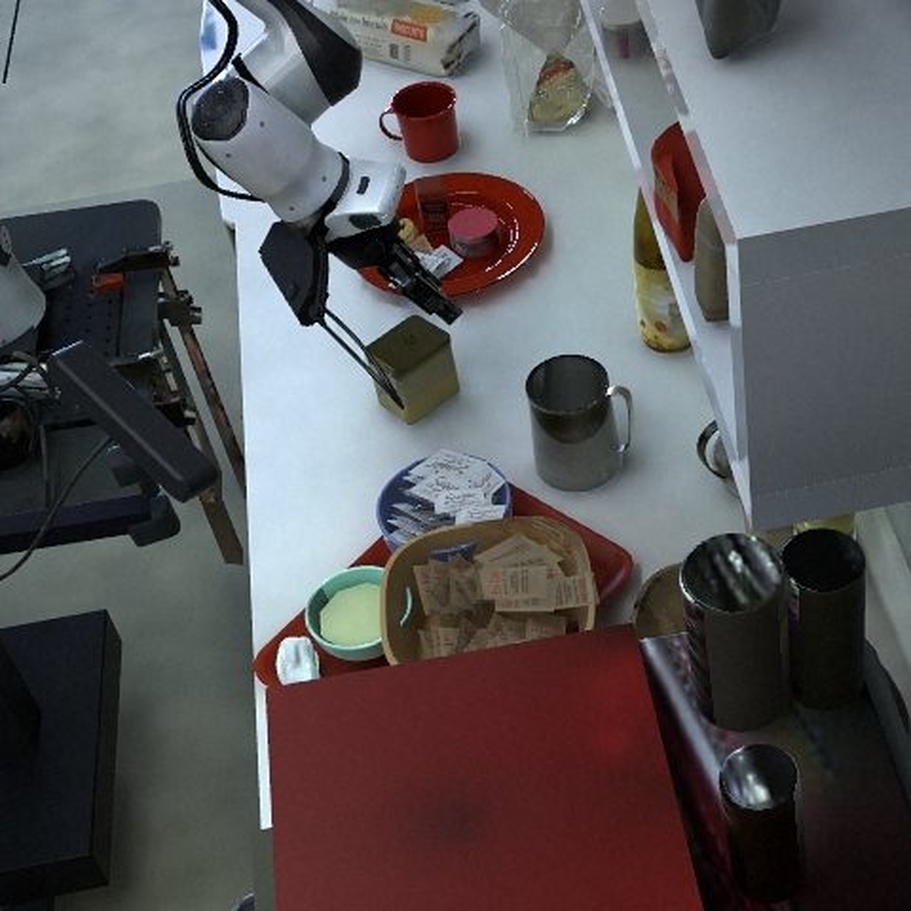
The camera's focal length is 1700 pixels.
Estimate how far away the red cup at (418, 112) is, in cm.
240.1
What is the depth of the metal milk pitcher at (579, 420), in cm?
191.2
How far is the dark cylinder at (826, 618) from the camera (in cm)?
106.8
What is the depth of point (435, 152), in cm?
236.1
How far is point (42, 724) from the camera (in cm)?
262.8
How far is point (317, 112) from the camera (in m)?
1.714
